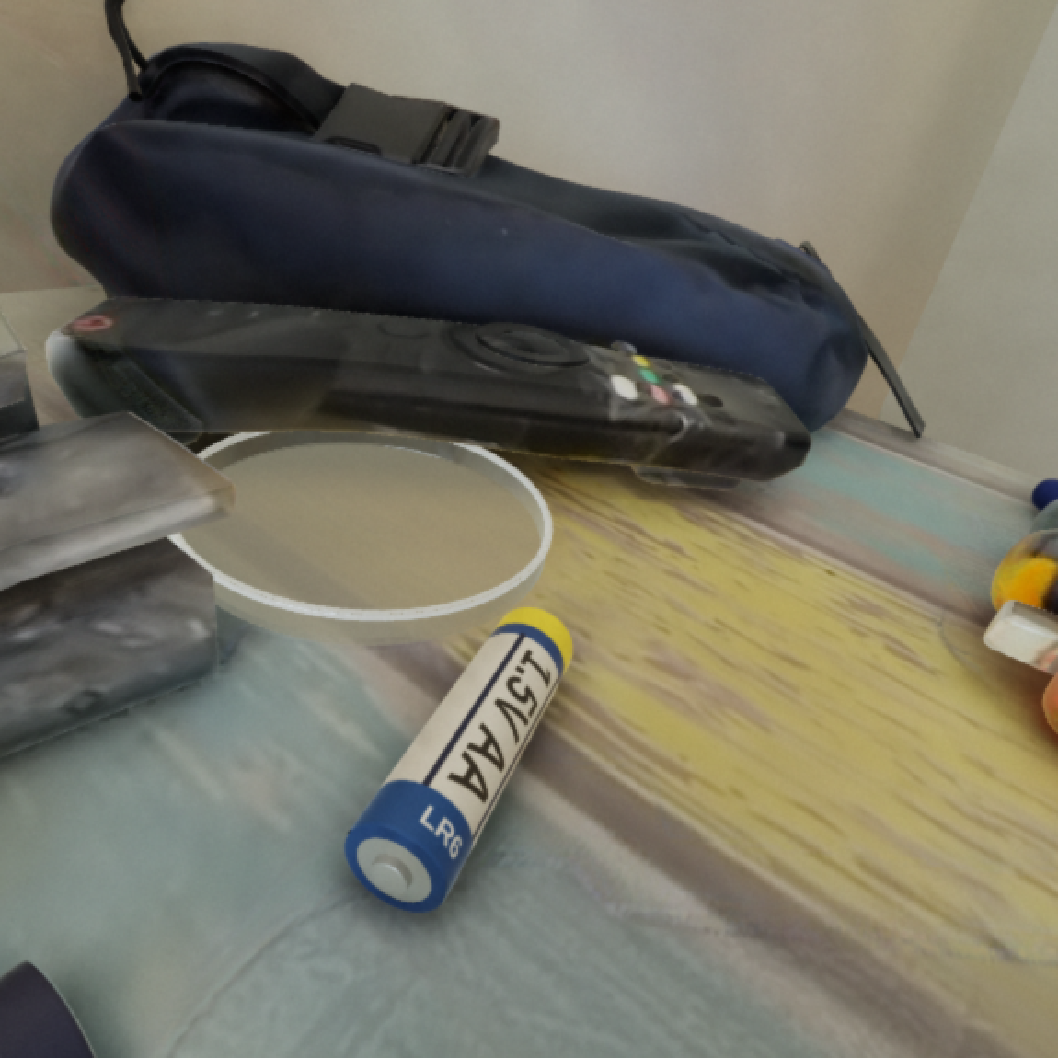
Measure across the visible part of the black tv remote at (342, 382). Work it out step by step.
Actual span: about 17.4 cm
Opposite edges: (46, 357), (800, 422)
Span in the image = sqrt((800 - 46)^2 + (422 - 357)^2) = 757 px
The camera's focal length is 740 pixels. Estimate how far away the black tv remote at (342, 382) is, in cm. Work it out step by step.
Depth = focal length * actual span / span in the image = 740 * 17.4 / 757 = 17.0 cm
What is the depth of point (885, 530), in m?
0.209
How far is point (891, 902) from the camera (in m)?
0.104
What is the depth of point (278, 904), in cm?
8.9
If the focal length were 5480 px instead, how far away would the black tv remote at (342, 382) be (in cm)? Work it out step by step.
Depth = focal length * actual span / span in the image = 5480 * 17.4 / 757 = 126.0 cm
